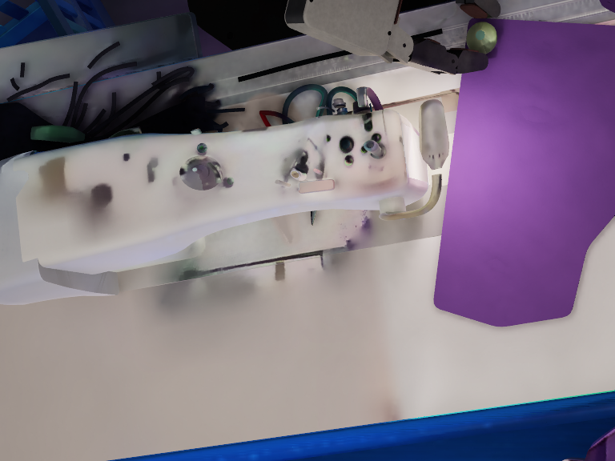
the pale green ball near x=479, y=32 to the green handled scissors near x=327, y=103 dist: 0.22 m
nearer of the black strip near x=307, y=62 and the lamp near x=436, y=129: the lamp
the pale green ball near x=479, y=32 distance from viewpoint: 1.62 m
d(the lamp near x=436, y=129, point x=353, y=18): 0.16 m
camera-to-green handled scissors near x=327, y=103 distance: 1.70 m
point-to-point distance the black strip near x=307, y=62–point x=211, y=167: 0.29 m
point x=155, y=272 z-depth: 1.75 m
